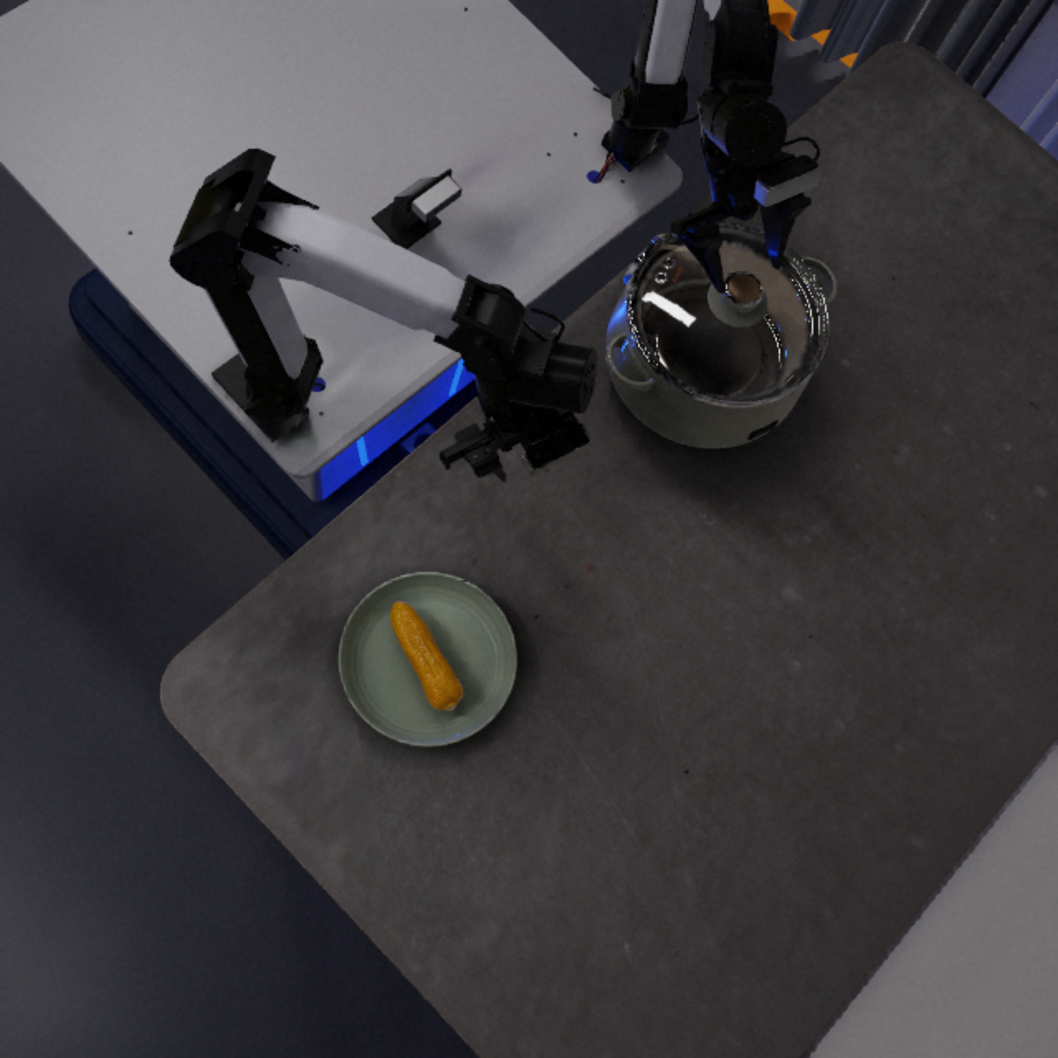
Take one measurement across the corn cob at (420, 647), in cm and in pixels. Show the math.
Actual size ≈ 13.2 cm
Endpoints: (397, 602), (452, 709)
Apparent size = sqrt((452 - 397)^2 + (709 - 602)^2) = 120 px
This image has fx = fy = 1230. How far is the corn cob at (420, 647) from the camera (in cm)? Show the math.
Depth = focal length * actual size / apparent size = 1230 * 13.2 / 120 = 135.3 cm
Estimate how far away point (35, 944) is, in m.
1.91
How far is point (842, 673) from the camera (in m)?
1.43
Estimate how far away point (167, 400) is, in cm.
210.4
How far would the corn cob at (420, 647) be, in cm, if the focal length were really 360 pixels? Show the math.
Depth = focal length * actual size / apparent size = 360 * 13.2 / 120 = 39.6 cm
